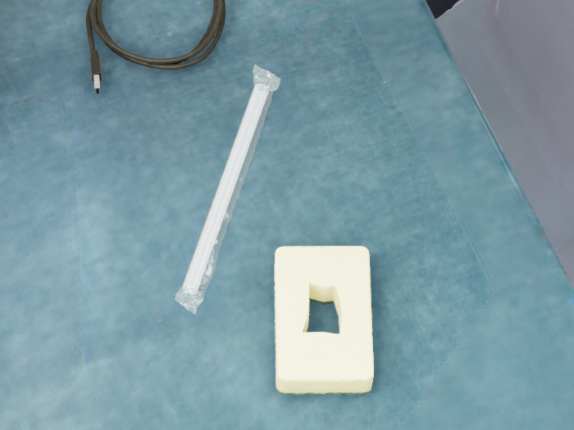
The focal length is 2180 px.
**What distance separates the wrapped tube near (191, 294) from the yellow sponge near (298, 353)?
[a] 0.10 m
[b] 0.05 m**
[a]

**Estimate depth: the wrapped tube near (191, 294).
[a] 12.54 m
[b] 6.35 m
[c] 3.21 m
[d] 1.63 m**
[d]

**Give me the range from the camera to the spot at pixel (287, 344).
[a] 0.93 m
[b] 1.59 m**
[b]

